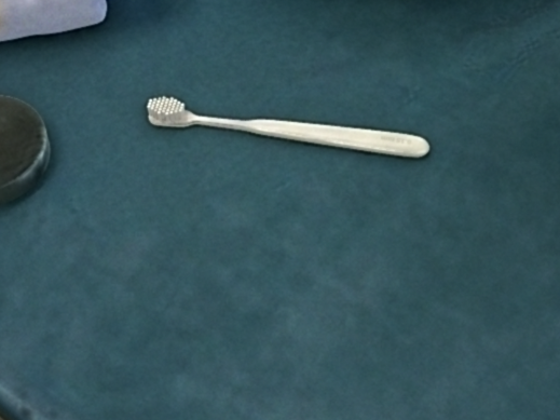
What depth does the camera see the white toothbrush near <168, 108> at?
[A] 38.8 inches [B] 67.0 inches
A
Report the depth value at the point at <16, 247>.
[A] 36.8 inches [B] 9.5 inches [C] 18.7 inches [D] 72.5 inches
A
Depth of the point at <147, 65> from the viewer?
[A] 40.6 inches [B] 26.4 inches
A
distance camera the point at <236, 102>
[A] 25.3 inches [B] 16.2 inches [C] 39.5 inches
C
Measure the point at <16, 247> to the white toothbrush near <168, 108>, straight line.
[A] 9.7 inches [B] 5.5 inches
B
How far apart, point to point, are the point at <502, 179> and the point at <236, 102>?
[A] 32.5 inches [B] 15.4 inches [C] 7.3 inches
C
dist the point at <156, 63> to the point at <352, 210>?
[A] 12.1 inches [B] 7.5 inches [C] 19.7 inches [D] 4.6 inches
B
